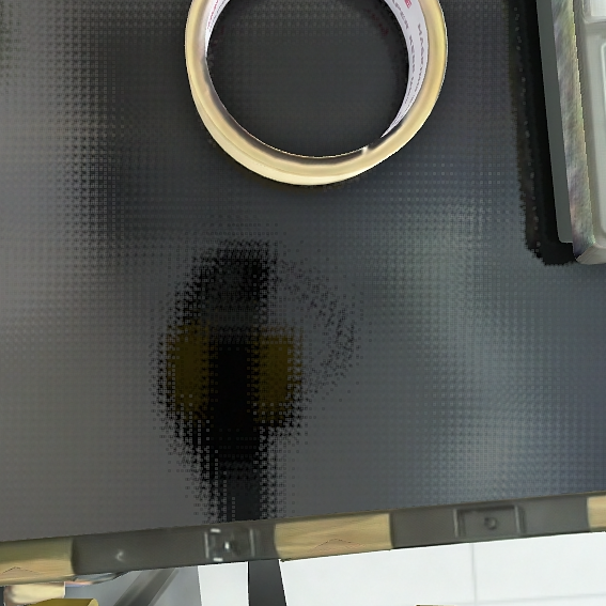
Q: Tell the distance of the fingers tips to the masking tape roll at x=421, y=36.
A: 23.2 centimeters
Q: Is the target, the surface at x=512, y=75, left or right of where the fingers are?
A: Right
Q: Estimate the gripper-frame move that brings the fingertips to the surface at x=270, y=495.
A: Right 0.3 centimeters, down 11.1 centimeters, forward 17.7 centimeters
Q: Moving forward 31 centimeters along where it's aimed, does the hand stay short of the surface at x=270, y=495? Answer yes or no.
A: No
